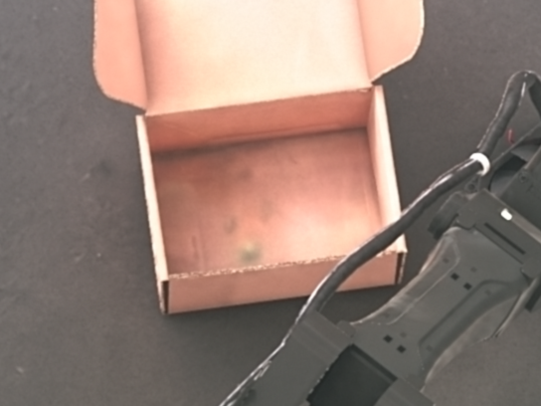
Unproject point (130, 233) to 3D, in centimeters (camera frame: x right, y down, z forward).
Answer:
(-10.1, 2.2, 247.5)

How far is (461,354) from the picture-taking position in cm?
245.1

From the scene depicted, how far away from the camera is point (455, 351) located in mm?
2101

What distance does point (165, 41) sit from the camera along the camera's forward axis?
2.417 meters

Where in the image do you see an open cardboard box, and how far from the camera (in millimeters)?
(343, 5), 2425 millimeters

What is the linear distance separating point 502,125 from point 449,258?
15.3cm

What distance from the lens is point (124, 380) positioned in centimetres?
244.2

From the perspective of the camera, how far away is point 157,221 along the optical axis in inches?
94.00

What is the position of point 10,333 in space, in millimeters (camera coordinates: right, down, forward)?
(-187, 94, 2451)

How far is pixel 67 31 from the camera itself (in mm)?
2521

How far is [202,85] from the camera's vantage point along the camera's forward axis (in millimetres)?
2414

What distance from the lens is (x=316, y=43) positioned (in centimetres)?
242.1
